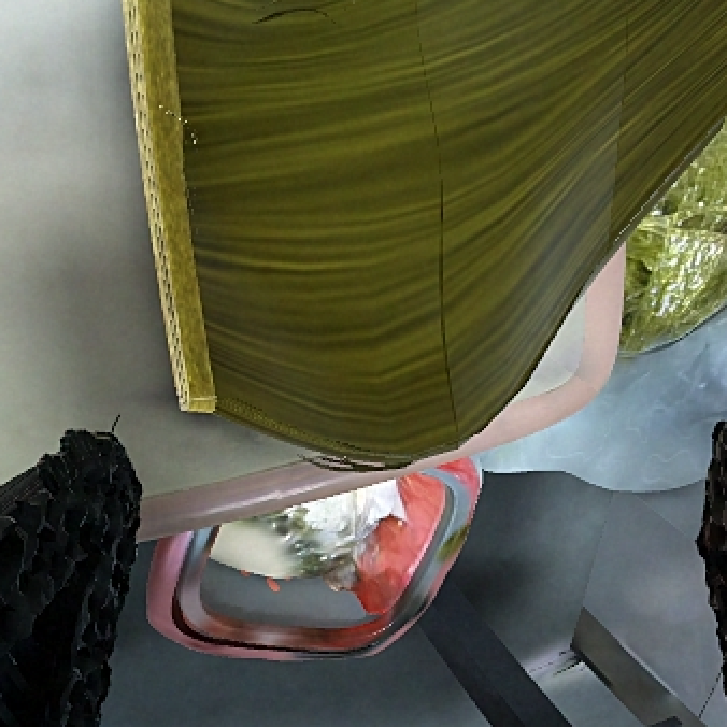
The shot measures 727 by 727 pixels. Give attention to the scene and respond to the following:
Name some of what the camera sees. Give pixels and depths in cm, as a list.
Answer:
- waste bin [287, 618]: 62.4 cm
- curved olive green sheet [317, 149]: 16.5 cm

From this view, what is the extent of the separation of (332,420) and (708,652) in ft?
3.012

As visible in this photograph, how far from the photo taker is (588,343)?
290 mm

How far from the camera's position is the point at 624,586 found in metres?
1.046

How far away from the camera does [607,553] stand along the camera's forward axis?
1.080m

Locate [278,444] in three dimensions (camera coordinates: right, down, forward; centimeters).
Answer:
(-2.8, 2.7, 25.8)

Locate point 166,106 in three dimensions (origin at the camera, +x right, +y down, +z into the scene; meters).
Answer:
(-0.049, -0.061, 0.177)

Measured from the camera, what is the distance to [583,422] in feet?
2.630

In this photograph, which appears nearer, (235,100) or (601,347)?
(235,100)

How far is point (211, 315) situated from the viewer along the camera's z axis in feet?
0.662

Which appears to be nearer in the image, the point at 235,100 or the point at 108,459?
the point at 108,459

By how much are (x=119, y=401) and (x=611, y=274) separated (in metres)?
0.182

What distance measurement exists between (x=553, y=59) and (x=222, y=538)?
1.754 feet

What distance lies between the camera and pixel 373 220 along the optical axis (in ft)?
0.501

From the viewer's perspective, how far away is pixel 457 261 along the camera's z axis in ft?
0.484

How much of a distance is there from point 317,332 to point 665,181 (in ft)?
0.428

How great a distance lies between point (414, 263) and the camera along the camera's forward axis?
147mm

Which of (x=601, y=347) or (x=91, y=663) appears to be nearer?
(x=91, y=663)
